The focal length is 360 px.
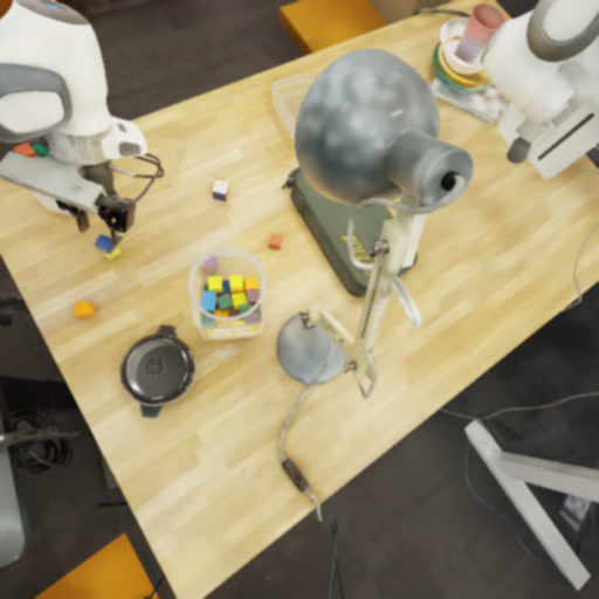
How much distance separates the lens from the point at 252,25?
6.384ft

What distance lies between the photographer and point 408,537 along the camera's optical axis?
4.410 ft

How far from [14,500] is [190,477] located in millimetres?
260

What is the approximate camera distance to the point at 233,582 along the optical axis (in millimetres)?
1223

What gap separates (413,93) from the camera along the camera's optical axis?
0.32m

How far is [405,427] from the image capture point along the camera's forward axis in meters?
0.72

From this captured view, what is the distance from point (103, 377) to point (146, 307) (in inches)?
5.91

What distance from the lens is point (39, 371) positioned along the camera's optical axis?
131.5 cm

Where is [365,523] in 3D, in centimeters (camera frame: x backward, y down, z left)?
(-133.5, 83.5, -24.6)

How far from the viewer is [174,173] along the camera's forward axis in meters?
0.80

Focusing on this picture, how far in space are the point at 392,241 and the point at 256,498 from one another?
540 mm

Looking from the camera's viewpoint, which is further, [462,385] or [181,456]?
[462,385]

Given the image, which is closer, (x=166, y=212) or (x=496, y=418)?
(x=166, y=212)

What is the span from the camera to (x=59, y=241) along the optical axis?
722 millimetres

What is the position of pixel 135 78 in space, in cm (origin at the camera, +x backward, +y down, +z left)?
(-173.6, -106.8, 79.6)

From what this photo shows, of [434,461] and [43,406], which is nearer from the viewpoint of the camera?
[43,406]

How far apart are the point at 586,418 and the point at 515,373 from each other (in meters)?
0.37
